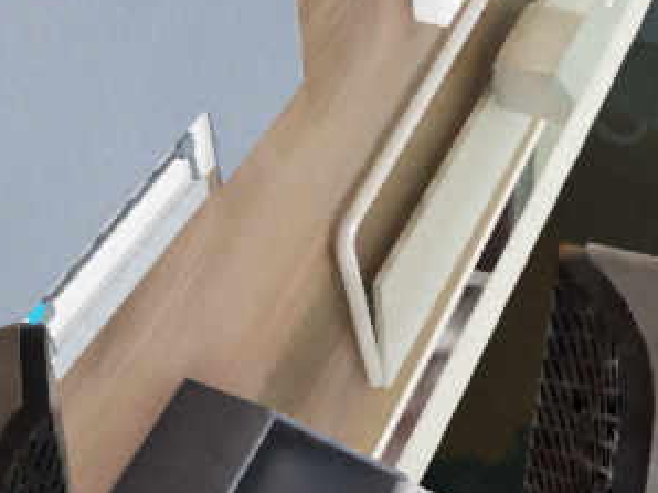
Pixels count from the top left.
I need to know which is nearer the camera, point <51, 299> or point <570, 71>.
point <51, 299>
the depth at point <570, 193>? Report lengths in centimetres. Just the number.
60.8
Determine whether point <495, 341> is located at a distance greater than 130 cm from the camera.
no
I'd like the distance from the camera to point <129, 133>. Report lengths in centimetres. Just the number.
37.4
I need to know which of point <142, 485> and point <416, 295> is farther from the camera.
point <416, 295>
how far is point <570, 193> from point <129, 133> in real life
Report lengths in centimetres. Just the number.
30.1
